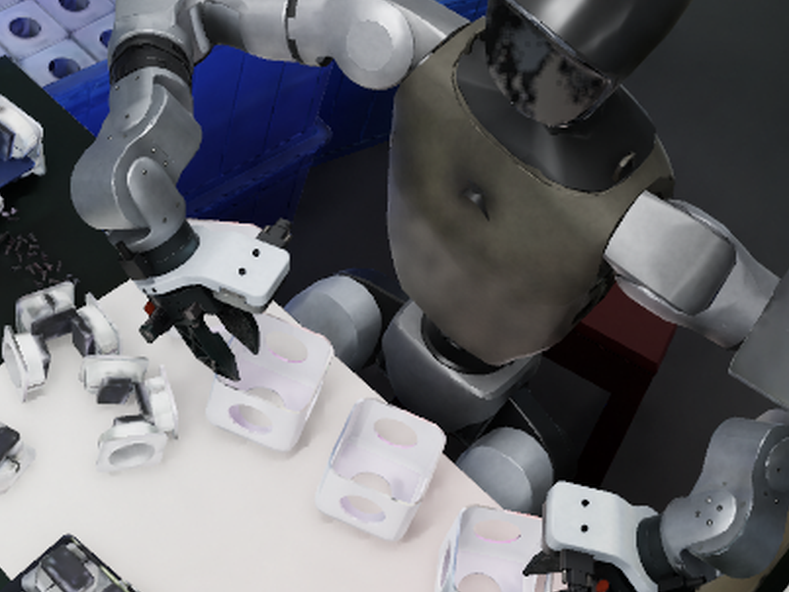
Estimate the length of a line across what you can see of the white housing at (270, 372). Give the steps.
True span ≈ 10.3 cm
Edges: (243, 438), (291, 323)
Span in the image = √((291 - 243)² + (438 - 323)²) = 125 px
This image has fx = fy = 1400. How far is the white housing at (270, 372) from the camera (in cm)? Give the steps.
Distance = focal length · true span / span in the image = 1400 · 10.3 / 125 = 115.4 cm
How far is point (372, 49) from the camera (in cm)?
103.9
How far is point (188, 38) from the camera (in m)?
1.07
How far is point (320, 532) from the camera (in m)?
1.15
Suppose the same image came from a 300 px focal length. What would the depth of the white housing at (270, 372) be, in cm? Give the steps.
Distance = focal length · true span / span in the image = 300 · 10.3 / 125 = 24.7 cm
